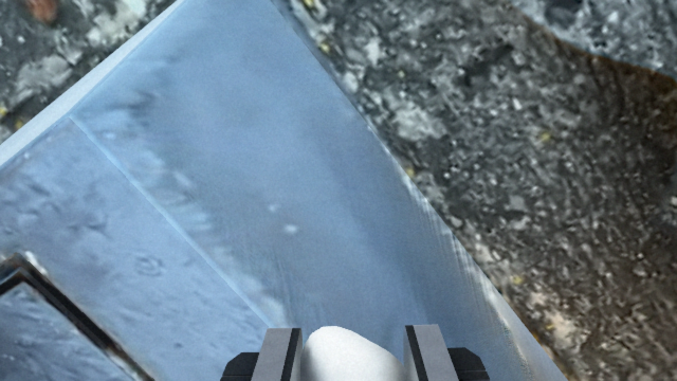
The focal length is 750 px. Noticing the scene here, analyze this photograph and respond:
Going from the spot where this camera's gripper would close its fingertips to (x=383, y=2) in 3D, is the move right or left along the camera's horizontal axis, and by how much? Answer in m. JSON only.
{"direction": "right", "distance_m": 0.029}

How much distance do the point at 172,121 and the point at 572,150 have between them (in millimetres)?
362

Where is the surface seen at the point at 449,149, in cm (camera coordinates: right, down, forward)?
(8.7, -3.2, 59.1)

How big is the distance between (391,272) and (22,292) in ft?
0.721

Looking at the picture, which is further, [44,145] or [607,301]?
[607,301]

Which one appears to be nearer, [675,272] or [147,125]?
[147,125]

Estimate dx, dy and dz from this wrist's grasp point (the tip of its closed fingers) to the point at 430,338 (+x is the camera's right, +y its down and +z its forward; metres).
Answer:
(0.014, -0.010, -0.006)

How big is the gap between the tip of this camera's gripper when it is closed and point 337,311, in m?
0.217

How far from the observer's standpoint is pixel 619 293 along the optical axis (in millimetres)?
644

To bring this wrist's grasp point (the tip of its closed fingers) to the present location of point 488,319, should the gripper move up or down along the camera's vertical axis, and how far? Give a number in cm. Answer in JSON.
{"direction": "down", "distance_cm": 6.0}

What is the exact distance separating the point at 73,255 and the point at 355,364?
188 mm

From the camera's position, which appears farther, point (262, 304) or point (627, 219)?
point (627, 219)

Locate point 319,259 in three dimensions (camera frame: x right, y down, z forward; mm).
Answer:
(-9, 35, 380)

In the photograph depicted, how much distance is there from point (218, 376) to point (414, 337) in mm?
194

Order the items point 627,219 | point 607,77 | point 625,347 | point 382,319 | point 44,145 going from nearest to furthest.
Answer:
point 44,145
point 382,319
point 607,77
point 627,219
point 625,347

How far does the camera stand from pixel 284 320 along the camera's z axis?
31.8 centimetres

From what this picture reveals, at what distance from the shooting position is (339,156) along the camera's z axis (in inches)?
19.24

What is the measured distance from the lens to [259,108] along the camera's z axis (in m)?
0.419

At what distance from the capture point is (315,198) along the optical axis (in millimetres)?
418

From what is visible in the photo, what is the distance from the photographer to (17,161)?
0.914ft

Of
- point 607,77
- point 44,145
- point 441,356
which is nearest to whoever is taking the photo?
point 441,356

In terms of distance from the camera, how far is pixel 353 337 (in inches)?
5.81

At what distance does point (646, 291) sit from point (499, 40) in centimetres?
26.0

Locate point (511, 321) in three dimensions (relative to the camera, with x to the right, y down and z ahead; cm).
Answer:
(14.5, 11.0, 63.4)

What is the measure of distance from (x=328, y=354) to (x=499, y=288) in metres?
0.526

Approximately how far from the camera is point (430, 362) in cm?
13.2

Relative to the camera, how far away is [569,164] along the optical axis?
59.2 cm
